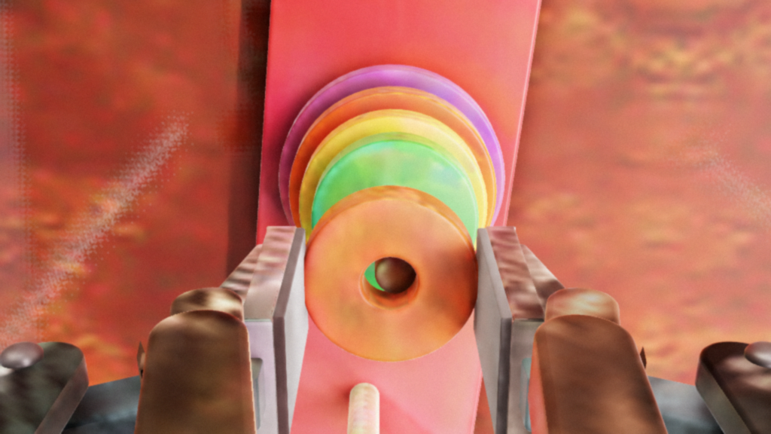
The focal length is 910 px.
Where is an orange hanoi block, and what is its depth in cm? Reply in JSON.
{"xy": [413, 216], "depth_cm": 15.1}
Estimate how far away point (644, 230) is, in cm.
23.2
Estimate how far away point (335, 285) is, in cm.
15.5
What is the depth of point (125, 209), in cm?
23.0
